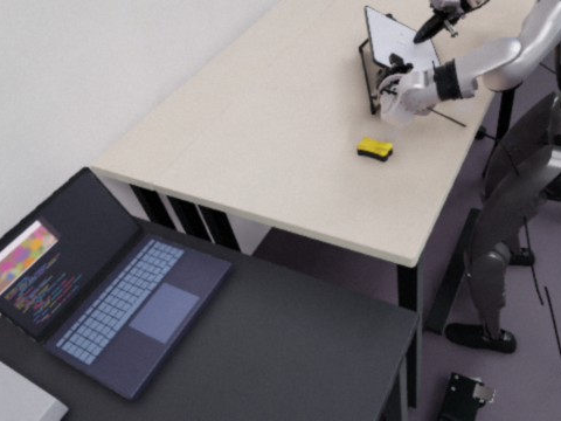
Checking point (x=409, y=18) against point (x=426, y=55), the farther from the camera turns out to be point (x=409, y=18).
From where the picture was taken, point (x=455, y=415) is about 119 cm away.
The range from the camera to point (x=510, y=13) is 124 cm.
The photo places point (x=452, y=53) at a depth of 115 cm.
